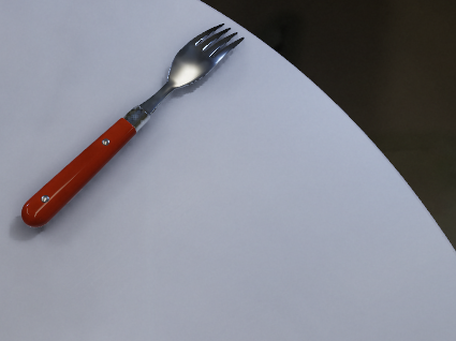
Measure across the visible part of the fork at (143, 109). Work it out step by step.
Actual span ≈ 18.9 cm
Endpoints: (25, 223), (229, 28)
Span in pixels = √((229 − 25)² + (223 − 28)²) = 282 px
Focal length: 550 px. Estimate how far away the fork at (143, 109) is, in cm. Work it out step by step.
Distance = focal length × actual span ÷ span in pixels = 550 × 18.9 ÷ 282 = 36.9 cm
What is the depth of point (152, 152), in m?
0.35
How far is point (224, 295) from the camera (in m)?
0.32
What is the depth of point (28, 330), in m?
0.31
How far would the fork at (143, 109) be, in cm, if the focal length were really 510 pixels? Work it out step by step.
Distance = focal length × actual span ÷ span in pixels = 510 × 18.9 ÷ 282 = 34.2 cm
